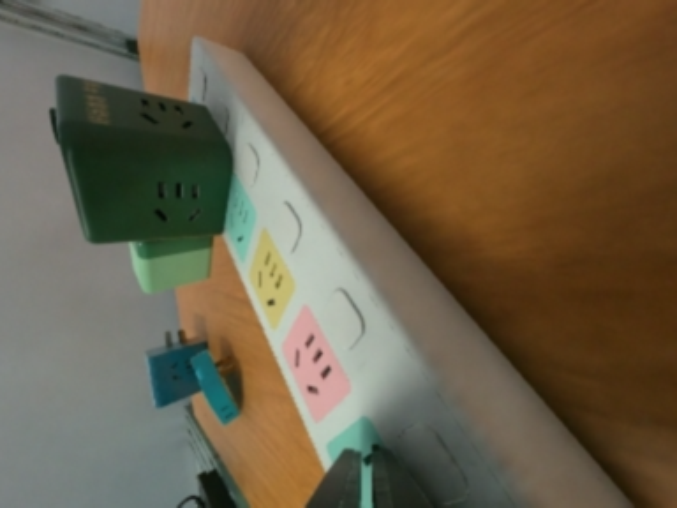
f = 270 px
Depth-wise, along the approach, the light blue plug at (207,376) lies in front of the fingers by seventeen centimetres.
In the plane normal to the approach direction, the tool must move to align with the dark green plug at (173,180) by nine centimetres to the left and nine centimetres up.
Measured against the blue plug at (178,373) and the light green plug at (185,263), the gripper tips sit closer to the light green plug.
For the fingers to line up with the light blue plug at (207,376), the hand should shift fifteen centimetres to the left.
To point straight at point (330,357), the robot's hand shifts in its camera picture up.
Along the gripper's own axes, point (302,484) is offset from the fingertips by five centimetres to the left, ten centimetres down and eleven centimetres forward.
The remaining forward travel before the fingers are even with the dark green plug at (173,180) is five centimetres.
